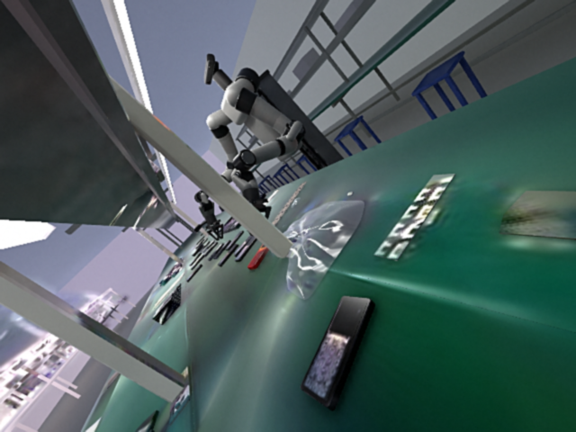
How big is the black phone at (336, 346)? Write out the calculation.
Real size ≈ 12.3 cm
Edge pixels: (316, 400), (356, 297)
Apparent size = √((356 - 316)² + (400 - 297)²) = 110 px
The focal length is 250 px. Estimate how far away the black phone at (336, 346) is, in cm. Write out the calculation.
Distance from the camera = focal length × real size / apparent size = 250 × 12.3 / 110 = 28.0 cm
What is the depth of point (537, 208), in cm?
24.2
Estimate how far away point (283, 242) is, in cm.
61.6
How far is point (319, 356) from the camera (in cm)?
30.0
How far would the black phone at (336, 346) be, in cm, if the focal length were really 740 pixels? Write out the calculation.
Distance from the camera = focal length × real size / apparent size = 740 × 12.3 / 110 = 82.7 cm
